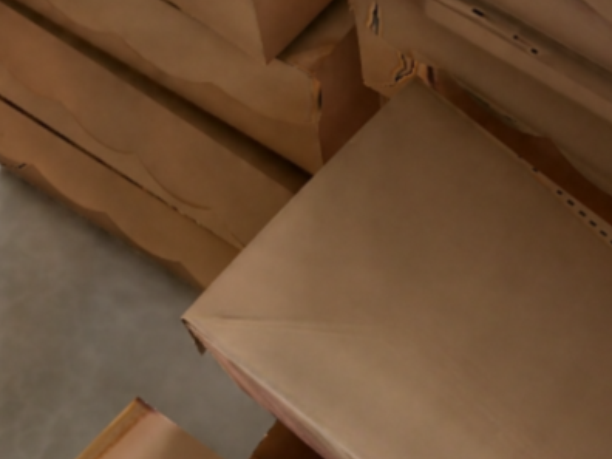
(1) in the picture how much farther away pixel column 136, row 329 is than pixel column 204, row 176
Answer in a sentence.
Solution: It's 12.2 centimetres deeper.
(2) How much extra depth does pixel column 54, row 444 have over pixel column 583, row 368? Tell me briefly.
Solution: Roughly 28.1 centimetres.
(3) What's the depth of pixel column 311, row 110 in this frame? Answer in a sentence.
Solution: Pixel column 311, row 110 sits about 70.1 centimetres away.
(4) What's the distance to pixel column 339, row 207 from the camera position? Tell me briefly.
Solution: About 61.5 centimetres from the camera.
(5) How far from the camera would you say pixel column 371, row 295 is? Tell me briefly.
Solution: Depth: 60.1 centimetres.
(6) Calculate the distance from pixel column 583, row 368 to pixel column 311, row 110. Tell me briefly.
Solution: About 15.9 centimetres.
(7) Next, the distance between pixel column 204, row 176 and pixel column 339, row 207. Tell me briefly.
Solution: About 16.1 centimetres apart.
